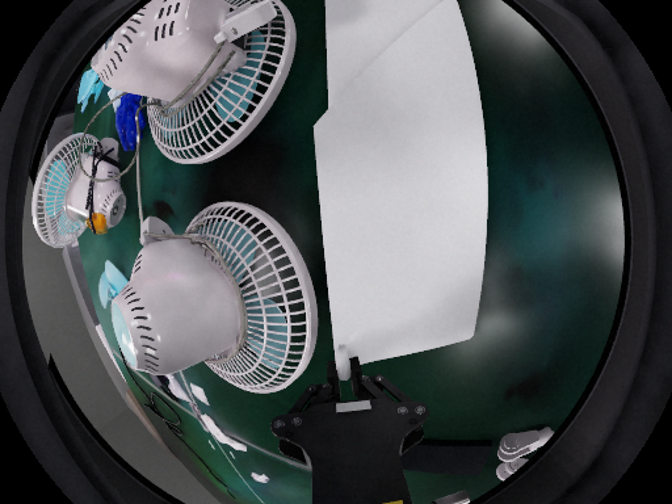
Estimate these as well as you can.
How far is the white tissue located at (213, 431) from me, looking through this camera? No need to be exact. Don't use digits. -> Seventeen inches.
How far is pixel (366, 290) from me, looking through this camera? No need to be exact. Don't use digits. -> Seven inches.
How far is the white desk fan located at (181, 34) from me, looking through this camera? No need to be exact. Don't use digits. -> Four inches.
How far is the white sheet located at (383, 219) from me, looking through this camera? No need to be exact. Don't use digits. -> Seven inches.
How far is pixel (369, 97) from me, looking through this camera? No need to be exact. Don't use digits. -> Six inches.
